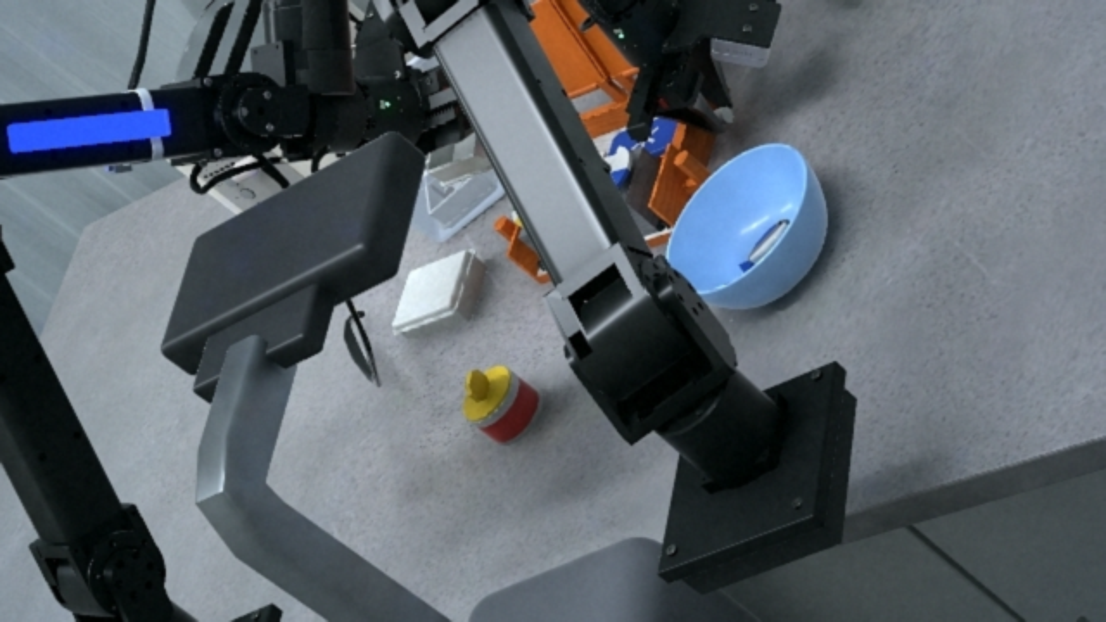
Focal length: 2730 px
[request] At what distance from the camera does the white block at (451, 299) appear?
a. 4.63 meters
b. 2.21 meters
[reply] b. 2.21 meters
[request] At what distance from the camera does the blue bowl at (738, 206) appear?
a. 1.15 meters
b. 2.00 meters
[reply] b. 2.00 meters
[request] At what distance from the camera does the yellow lid at (495, 386) appear?
a. 2.07 meters
b. 1.06 meters
[reply] a. 2.07 meters
[request] At what distance from the camera does the food tin at (503, 424) appear?
a. 2.06 meters
b. 3.18 meters
c. 4.93 meters
[reply] a. 2.06 meters
[request] Find the true width of the white block at (451, 299).
a. 0.13 meters
b. 0.08 meters
c. 0.34 meters
d. 0.21 meters
[reply] b. 0.08 meters
